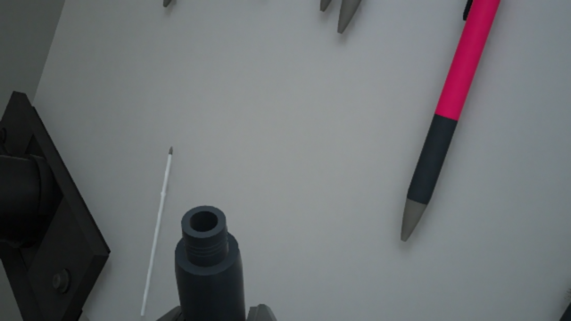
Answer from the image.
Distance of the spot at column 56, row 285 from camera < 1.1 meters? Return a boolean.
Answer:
True
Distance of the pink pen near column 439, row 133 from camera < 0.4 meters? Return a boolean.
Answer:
True
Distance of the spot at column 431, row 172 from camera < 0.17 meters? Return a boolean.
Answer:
False
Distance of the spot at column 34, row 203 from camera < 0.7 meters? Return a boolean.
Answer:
True
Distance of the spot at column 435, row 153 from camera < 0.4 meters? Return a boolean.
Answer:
True
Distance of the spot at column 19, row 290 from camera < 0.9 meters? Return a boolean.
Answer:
True
